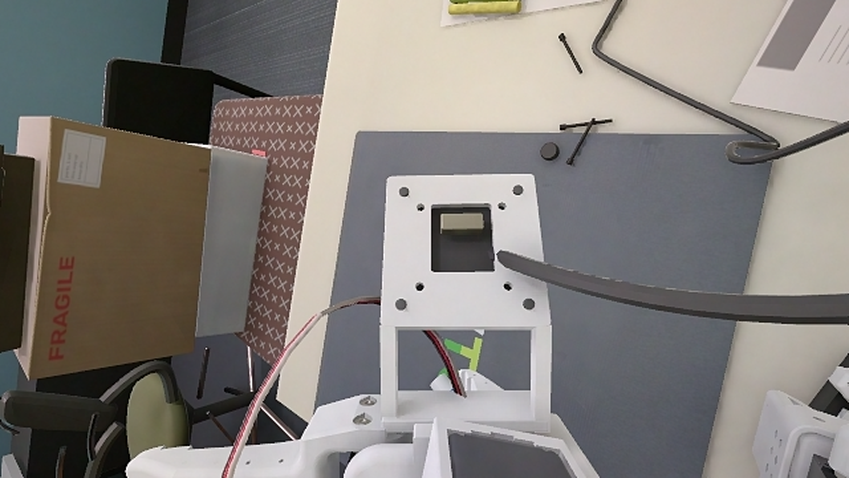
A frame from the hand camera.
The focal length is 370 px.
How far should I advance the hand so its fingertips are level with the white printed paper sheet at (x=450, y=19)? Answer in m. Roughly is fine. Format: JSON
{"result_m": 0.23}

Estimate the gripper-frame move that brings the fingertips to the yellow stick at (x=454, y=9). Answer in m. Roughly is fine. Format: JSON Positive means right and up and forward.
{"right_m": 0.03, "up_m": 0.29, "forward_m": 0.22}

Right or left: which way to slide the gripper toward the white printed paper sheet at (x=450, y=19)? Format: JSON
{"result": "right"}

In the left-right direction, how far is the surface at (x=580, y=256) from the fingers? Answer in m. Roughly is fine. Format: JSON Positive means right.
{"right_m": 0.13}

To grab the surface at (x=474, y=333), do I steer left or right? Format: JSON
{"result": "right"}

